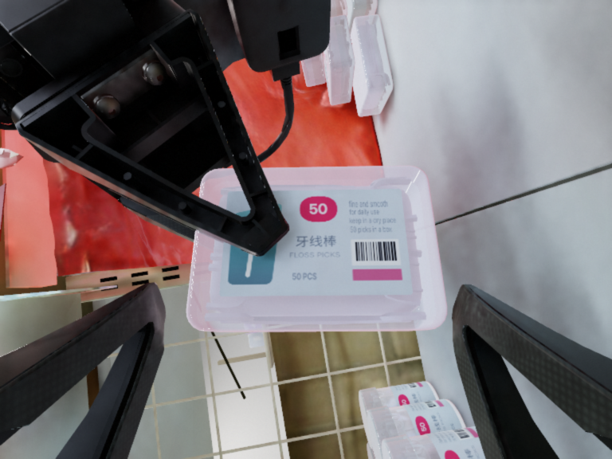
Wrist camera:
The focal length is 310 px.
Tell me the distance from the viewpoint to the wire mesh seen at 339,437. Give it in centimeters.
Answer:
Estimated at 34.6 cm.
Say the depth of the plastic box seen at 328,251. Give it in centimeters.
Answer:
10.1 cm from the camera.
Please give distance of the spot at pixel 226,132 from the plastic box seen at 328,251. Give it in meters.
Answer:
Around 0.057 m.
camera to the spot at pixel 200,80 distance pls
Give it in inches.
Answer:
The depth is 4.1 in.
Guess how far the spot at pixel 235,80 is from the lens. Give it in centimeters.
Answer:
Maybe 36.3 cm.
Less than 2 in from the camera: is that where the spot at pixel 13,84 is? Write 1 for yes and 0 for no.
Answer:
0
